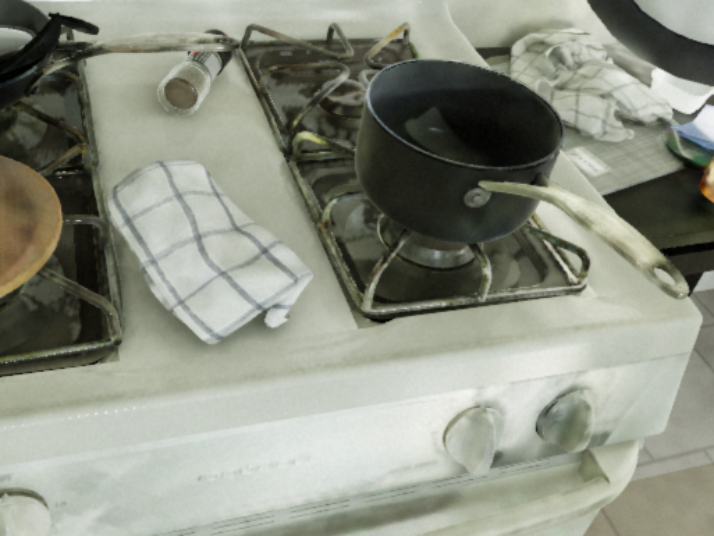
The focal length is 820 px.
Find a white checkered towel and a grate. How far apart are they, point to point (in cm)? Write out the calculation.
White checkered towel: at (231, 276), depth ≈ 59.6 cm
Grate: at (582, 274), depth ≈ 69.7 cm
Offset across the image ≈ 28.6 cm
Depth offset = 69.7 - 59.6 = 10.1 cm
Distance = √(offset across the image² + depth offset²) = √(28.6² + 10.1²) = 30.3 cm
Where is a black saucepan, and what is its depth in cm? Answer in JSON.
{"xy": [483, 177], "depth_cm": 61.5}
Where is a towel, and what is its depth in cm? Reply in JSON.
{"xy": [558, 66], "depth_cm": 128.0}
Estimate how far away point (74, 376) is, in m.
0.550
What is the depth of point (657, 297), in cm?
69.6
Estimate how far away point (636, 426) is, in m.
0.717
